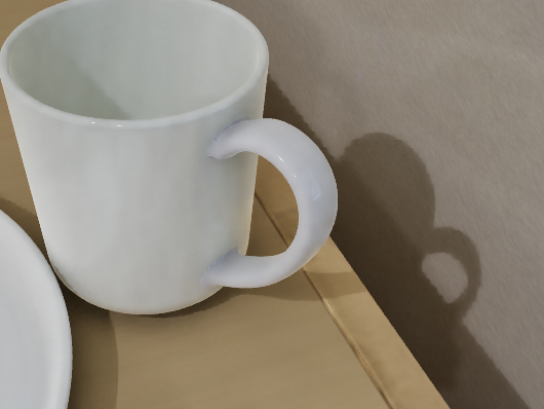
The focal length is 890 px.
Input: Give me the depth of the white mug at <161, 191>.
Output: approx. 11.4 inches
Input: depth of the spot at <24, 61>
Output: approx. 12.4 inches
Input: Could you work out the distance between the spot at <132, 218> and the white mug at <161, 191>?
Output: approx. 0.6 inches
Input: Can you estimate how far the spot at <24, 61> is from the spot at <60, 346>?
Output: approx. 4.0 inches
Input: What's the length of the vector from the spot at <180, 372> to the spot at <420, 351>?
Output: approx. 10.5 inches
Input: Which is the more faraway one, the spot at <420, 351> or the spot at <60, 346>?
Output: the spot at <420, 351>
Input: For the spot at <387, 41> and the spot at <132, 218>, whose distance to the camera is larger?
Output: the spot at <387, 41>
